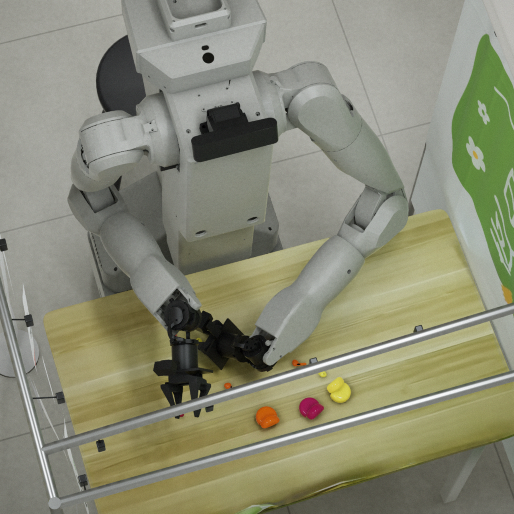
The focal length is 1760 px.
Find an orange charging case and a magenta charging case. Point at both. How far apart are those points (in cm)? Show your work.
Orange charging case: pixel (266, 419), depth ≈ 403.0 cm
Magenta charging case: pixel (310, 403), depth ≈ 406.3 cm
Gap in the image plane ≈ 10.7 cm
Depth gap = 406.3 - 403.0 = 3.3 cm
Total distance = sqrt(gap in the image plane^2 + depth gap^2) = sqrt(10.7^2 + 3.3^2) = 11.2 cm
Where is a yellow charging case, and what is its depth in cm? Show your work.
Position in the image: (337, 386)
Edges: (331, 382), (346, 400)
Size in the image = sqrt((346 - 331)^2 + (400 - 382)^2) = 23 px
Physical size ≈ 5.5 cm
Depth = focal length * physical size / size in the image = 1760 * 5.5 / 23 = 420.9 cm
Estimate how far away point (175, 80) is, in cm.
354.3
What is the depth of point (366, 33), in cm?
532.5
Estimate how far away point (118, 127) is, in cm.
363.0
